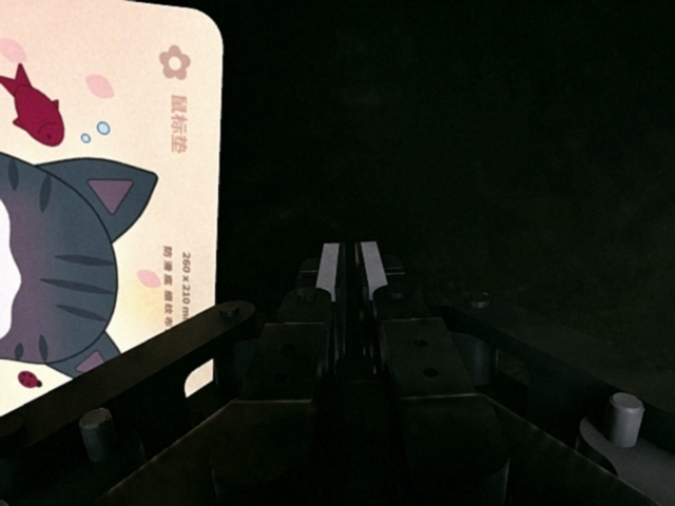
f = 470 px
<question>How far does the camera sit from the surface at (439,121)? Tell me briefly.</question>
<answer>Its depth is about 22.7 centimetres.</answer>
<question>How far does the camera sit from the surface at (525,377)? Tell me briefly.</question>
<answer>Its depth is about 27.7 centimetres.</answer>
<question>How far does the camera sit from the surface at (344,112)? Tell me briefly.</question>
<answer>Its depth is about 22.7 centimetres.</answer>
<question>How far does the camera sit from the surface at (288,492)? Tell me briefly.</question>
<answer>Its depth is about 5.9 centimetres.</answer>
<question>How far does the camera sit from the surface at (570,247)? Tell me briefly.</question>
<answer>Its depth is about 24.7 centimetres.</answer>
